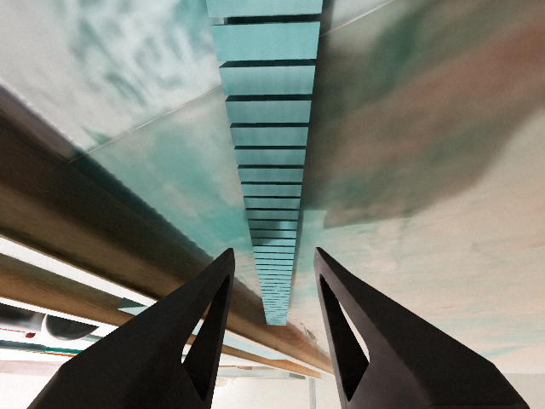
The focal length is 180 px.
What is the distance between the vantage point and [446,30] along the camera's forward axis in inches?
2.20

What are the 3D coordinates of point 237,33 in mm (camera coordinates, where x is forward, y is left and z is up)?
(46, 9, 43)

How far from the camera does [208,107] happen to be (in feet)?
0.245

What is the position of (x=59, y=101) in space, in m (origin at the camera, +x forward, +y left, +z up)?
(0.076, 0.088, 0.042)

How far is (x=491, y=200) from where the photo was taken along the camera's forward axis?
0.102 m

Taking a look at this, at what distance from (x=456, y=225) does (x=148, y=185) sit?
0.191 meters

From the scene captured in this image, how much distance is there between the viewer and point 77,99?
2.94 inches

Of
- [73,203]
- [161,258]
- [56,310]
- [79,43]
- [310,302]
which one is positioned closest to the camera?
[79,43]

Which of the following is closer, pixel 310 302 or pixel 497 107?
pixel 497 107

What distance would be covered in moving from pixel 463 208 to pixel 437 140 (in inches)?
2.26

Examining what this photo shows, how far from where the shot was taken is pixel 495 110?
0.071 metres

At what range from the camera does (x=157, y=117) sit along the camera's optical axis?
0.078 m

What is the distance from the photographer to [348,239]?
0.134 meters

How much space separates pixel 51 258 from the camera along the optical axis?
8.4 centimetres

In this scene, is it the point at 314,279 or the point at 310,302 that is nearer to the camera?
the point at 314,279

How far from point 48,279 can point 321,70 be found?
25.6 centimetres

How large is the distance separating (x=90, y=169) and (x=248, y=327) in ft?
0.698
